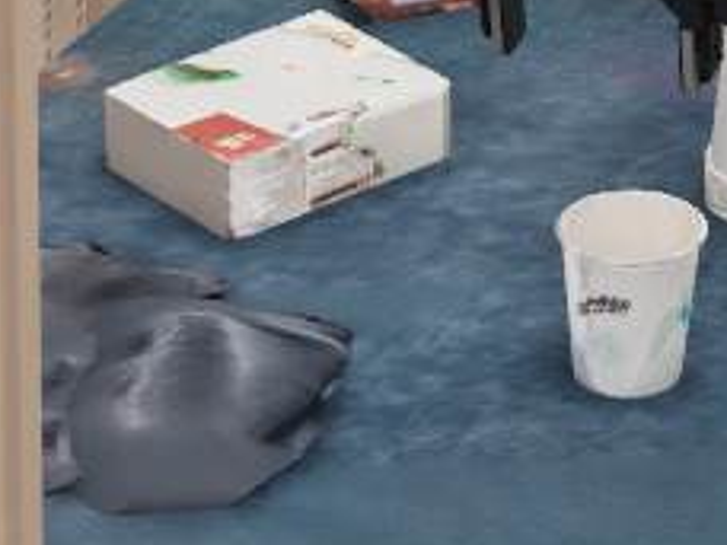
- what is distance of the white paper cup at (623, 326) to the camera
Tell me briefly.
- The camera is 3.45 m from the white paper cup at (623, 326).
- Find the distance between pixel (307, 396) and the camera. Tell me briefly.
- About 3.44 m from the camera.
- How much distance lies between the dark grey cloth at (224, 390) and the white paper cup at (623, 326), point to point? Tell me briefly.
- roughly 0.20 m
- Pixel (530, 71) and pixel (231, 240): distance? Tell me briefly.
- They're about 0.25 m apart.
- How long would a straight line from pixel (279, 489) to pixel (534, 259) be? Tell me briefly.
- Straight line: 0.26 m.
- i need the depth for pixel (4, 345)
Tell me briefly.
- That's 2.62 m.
